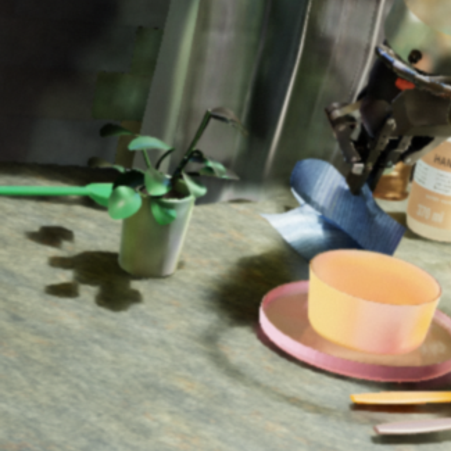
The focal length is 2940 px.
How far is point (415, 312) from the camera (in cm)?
253.4
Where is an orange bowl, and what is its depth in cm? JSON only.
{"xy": [383, 292], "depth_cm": 263.2}
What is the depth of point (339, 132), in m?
2.66
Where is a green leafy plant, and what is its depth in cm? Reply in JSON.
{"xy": [153, 246], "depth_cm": 260.5}
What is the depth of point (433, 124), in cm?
255.7
